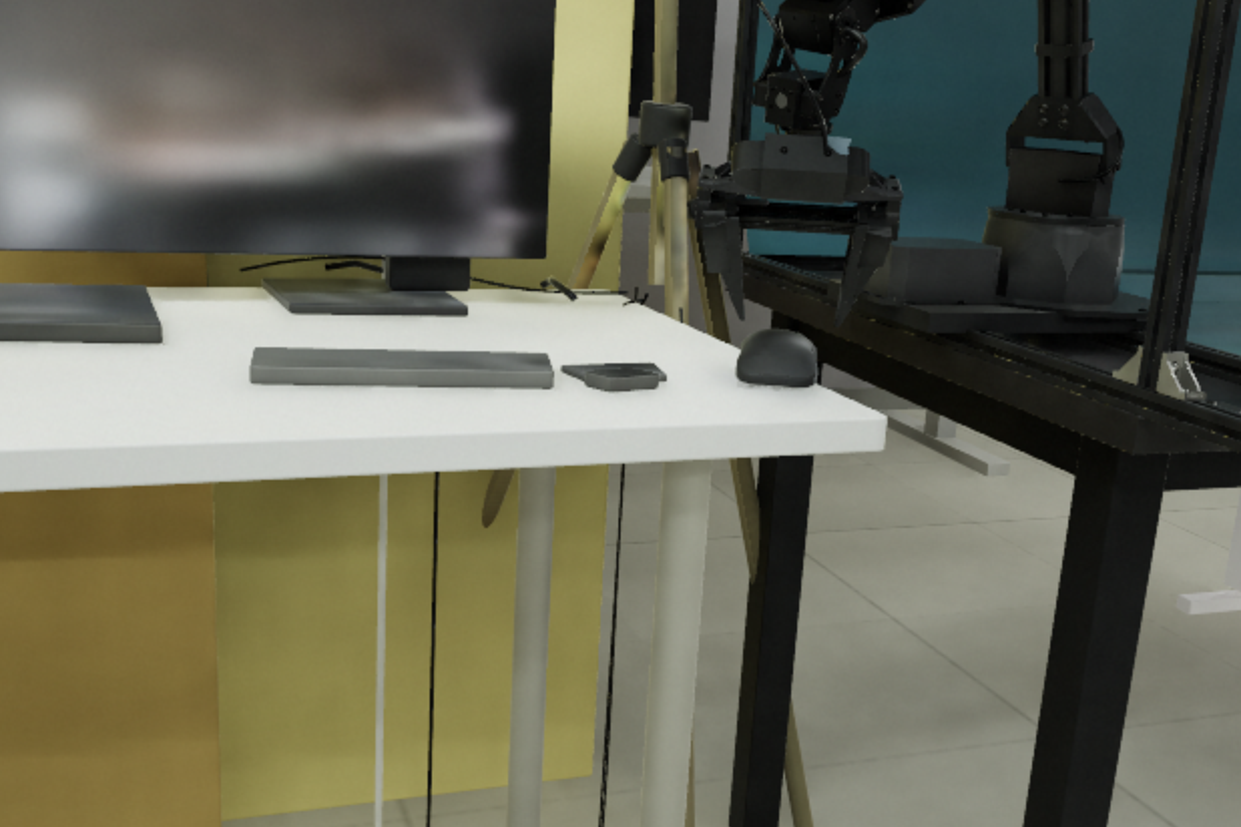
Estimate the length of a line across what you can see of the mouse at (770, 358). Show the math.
Real size: about 6.3 cm
Edge pixels: (736, 358), (816, 358)
Apparent size = 816 - 736 = 80 px
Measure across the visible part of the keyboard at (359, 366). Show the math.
Real size: about 21.4 cm
Edge pixels: (249, 365), (554, 370)
Apparent size = sqrt((554 - 249)^2 + (370 - 365)^2) = 305 px
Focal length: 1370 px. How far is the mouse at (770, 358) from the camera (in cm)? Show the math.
Distance = focal length * real size / apparent size = 1370 * 6.3 / 80 = 107.9 cm
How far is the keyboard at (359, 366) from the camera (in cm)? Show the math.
Distance = focal length * real size / apparent size = 1370 * 21.4 / 305 = 96.1 cm
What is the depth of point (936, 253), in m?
1.194
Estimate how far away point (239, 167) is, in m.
1.241
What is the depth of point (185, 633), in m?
1.460
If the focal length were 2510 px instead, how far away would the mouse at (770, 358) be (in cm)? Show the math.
Distance = focal length * real size / apparent size = 2510 * 6.3 / 80 = 197.7 cm
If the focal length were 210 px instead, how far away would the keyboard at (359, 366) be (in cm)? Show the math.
Distance = focal length * real size / apparent size = 210 * 21.4 / 305 = 14.7 cm
